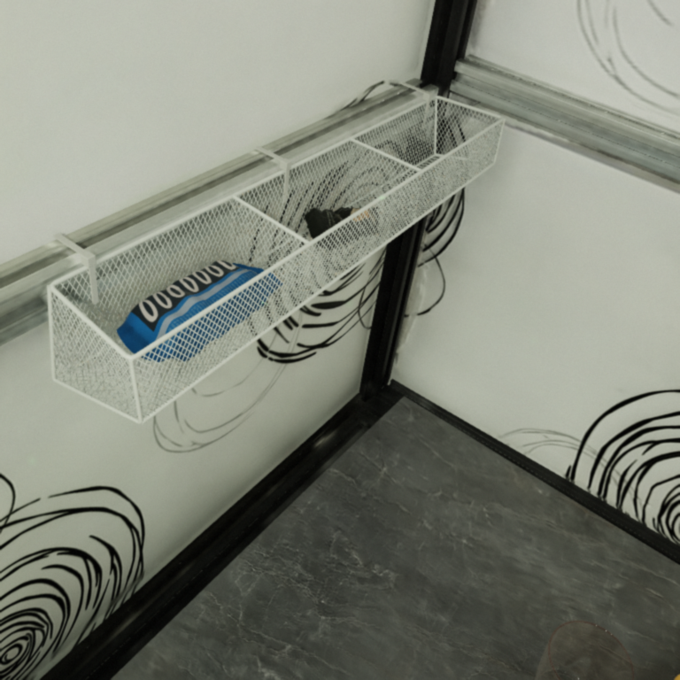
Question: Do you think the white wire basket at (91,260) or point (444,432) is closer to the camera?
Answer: white wire basket at (91,260)

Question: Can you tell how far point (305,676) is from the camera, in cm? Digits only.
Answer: 66.7

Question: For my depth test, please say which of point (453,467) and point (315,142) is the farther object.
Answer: point (453,467)

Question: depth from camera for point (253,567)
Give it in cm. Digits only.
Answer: 74.3

